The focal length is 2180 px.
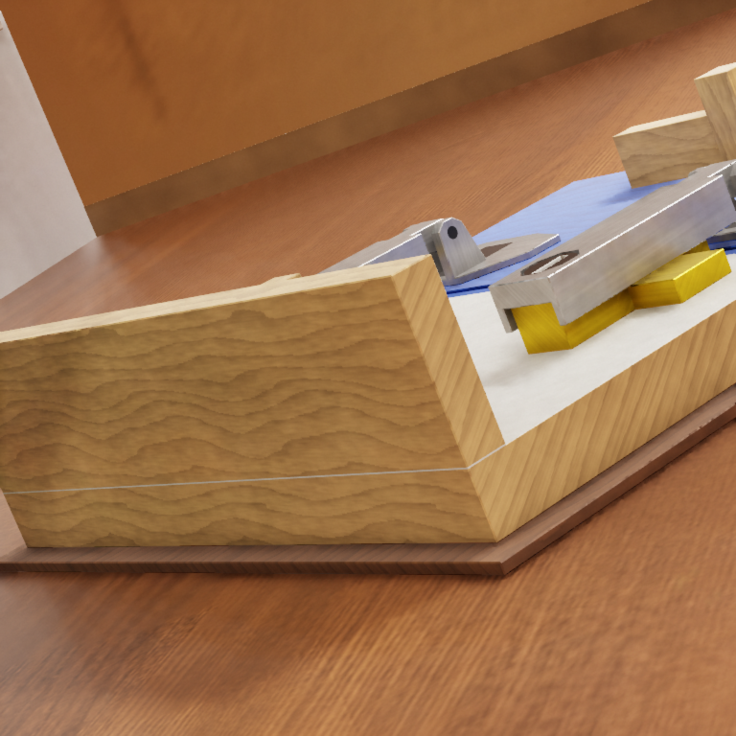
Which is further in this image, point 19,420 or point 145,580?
point 19,420

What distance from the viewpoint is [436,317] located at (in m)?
0.455

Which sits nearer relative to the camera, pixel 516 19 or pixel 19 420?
pixel 19 420

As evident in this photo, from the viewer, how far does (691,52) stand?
1.177 meters

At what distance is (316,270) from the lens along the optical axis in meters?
0.948

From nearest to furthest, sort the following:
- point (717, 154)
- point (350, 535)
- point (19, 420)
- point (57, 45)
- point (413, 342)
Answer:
point (413, 342) < point (350, 535) < point (19, 420) < point (717, 154) < point (57, 45)

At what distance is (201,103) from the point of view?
4.644ft

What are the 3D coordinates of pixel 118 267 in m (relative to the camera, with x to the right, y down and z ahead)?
(-0.143, -0.057, 1.246)

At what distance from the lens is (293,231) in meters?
1.102

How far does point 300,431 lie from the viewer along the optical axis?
0.498 metres

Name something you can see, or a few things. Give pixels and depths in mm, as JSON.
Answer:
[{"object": "mat", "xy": [56, 557], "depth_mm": 605}, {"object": "hinge", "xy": [677, 228], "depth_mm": 543}]

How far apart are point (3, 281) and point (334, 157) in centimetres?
21.9

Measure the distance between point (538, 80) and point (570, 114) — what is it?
223 mm

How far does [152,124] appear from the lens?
143.0 cm

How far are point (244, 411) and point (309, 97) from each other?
901mm

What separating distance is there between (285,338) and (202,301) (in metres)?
0.037

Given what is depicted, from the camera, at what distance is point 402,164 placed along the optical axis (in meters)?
1.195

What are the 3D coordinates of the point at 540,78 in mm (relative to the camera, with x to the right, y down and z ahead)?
(106, -179, 1346)
